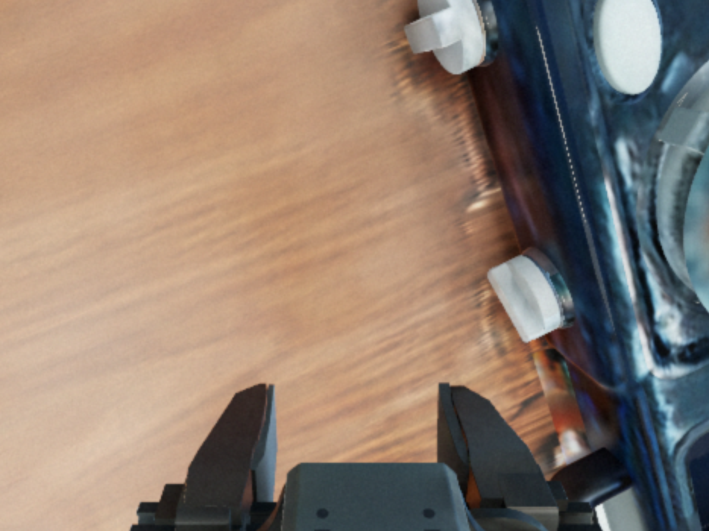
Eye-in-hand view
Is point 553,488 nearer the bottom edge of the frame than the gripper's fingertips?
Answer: Yes.
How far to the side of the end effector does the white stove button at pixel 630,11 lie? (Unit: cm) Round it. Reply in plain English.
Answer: With respect to the gripper tips, the lateral displacement of the white stove button at pixel 630,11 is 7 cm to the right.
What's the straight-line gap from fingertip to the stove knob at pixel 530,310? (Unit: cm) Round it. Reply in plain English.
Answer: Measured from the fingertips, the stove knob at pixel 530,310 is 7 cm away.
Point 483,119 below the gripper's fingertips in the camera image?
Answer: No.
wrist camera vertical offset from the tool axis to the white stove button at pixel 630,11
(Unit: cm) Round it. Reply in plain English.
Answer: In the end effector frame, the vertical misalignment between the approach axis and the white stove button at pixel 630,11 is 10 cm up.
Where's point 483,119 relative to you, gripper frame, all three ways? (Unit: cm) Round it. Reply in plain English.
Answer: The hand-frame displacement from the fingertips to point 483,119 is 4 cm to the right, 7 cm up and 7 cm forward.
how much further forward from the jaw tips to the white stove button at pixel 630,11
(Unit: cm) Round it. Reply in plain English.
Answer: The forward offset of the white stove button at pixel 630,11 from the gripper's fingertips along the gripper's pointing direction is 3 cm.
